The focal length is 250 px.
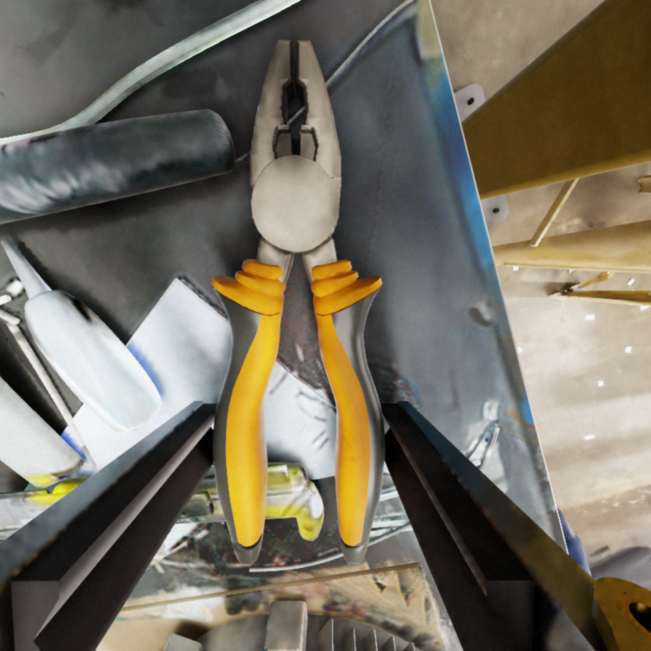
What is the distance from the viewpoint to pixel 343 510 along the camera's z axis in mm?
105

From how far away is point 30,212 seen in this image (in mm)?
79

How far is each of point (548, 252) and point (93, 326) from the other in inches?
35.97

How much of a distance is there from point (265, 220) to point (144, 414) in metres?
0.096

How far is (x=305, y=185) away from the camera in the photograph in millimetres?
76

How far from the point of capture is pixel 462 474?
0.066 metres

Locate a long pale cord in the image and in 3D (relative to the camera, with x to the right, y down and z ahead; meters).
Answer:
[87, 116], at (-0.082, -0.072, 0.078)

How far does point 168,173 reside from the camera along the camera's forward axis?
74mm

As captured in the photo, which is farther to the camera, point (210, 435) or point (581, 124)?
point (581, 124)

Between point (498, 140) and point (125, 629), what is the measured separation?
0.711 m

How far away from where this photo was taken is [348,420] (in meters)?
0.094

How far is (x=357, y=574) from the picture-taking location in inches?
6.44

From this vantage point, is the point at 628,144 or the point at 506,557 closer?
the point at 506,557

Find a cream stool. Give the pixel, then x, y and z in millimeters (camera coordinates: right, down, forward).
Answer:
(645, 250), at (610, -150, 501)

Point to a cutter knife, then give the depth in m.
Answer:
(283, 482), 0.123 m

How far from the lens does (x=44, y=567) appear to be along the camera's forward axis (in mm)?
42

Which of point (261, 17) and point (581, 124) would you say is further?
point (581, 124)

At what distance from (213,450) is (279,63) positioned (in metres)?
0.130

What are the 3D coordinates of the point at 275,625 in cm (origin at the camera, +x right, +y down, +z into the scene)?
(-3.1, 17.2, 15.7)

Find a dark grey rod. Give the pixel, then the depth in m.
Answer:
(62, 166), 0.070 m

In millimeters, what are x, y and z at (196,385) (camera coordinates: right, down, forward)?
(-62, 27, 118)
